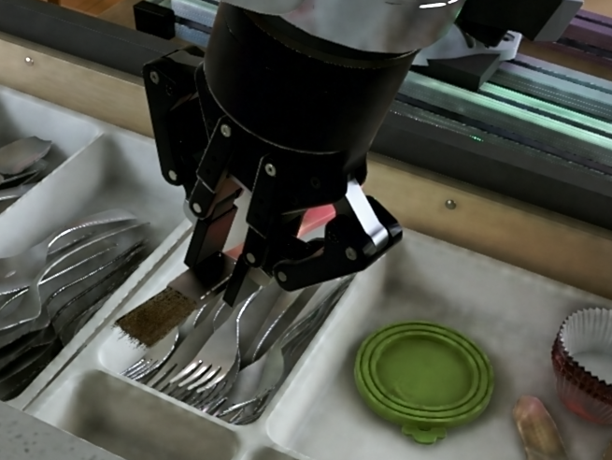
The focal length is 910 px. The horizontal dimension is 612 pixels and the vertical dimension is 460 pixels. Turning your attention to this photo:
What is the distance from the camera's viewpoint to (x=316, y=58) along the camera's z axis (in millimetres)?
306

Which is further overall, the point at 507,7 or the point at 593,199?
the point at 593,199

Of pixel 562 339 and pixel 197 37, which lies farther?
pixel 197 37

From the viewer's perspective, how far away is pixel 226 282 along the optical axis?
1.454 ft

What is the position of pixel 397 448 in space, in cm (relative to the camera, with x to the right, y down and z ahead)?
(5.9, 14.0, 57.9)

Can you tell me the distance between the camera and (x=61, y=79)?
75.8 centimetres

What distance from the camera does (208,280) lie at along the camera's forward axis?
1.443ft

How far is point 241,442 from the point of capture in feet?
1.70

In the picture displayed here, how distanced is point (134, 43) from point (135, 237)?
0.15 metres

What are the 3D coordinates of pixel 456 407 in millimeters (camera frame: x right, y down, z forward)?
(99, 117, 597)

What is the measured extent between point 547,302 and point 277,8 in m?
0.42

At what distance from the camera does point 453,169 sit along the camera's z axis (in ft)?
2.14

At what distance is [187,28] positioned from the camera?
860mm

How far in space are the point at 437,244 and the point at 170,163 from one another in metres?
0.29

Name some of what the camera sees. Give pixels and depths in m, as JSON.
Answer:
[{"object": "large spoon", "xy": [18, 150], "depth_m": 0.773}, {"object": "green lid", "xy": [433, 356], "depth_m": 0.638}, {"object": "pastry brush", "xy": [210, 274], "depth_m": 0.444}, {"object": "fluted cup", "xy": [602, 368], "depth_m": 0.619}]

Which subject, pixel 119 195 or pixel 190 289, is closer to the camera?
pixel 190 289

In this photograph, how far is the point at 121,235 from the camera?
719 millimetres

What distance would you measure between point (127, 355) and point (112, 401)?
0.143 feet
